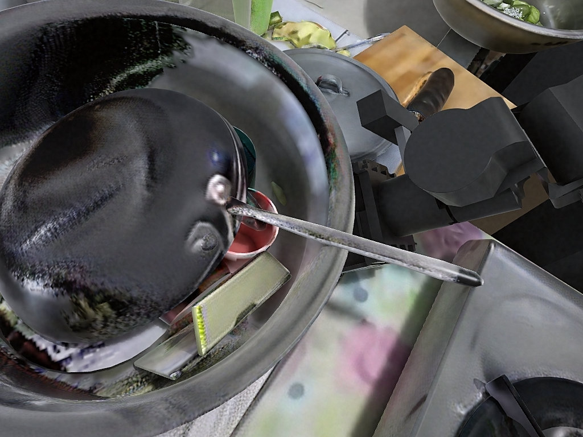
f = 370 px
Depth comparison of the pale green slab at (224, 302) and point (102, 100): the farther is point (102, 100).
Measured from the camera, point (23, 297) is twenty-eight centimetres away.
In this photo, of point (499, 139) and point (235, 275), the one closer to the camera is point (499, 139).
